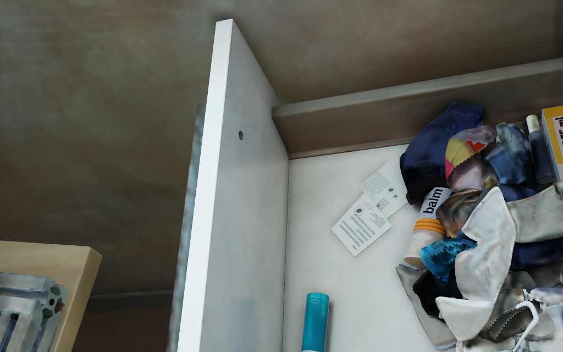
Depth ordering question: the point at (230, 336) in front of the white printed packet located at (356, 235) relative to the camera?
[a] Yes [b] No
[a]
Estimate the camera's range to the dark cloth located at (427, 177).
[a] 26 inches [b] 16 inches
[a]
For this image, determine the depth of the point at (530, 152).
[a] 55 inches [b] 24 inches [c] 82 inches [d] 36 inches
[b]
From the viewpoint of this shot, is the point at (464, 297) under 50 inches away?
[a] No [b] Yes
[b]
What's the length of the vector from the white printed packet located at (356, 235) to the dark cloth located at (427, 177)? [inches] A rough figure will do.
4 inches
